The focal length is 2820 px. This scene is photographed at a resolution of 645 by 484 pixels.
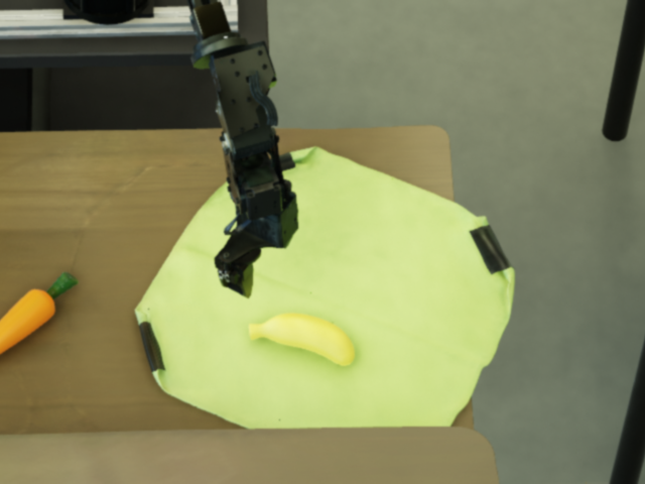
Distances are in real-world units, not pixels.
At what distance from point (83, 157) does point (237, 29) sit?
207 millimetres

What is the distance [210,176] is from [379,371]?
0.256 metres

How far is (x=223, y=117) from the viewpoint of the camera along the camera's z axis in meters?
2.284

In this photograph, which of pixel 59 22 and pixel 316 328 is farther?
pixel 59 22

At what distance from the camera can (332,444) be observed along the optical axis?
229.4 centimetres

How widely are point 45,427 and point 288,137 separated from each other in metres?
0.373

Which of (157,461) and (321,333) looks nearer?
(157,461)

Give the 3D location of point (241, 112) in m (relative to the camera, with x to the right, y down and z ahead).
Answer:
(-0.066, -0.105, 2.278)

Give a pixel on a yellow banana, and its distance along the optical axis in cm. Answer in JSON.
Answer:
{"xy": [332, 335], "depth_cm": 246.4}

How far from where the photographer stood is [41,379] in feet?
8.089

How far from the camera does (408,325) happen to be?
250.4cm

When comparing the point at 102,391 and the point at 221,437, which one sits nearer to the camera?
the point at 221,437

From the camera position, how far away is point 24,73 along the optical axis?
293.9 centimetres

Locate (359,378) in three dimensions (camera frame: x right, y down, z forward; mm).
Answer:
(32, 120, 2473)

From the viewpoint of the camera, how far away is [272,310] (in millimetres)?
2508

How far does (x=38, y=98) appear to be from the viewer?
10.031 ft

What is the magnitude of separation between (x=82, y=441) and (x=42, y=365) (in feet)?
0.652

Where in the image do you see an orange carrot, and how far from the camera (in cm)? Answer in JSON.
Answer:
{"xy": [16, 326], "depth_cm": 246.6}

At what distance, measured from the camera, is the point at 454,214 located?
256.9cm
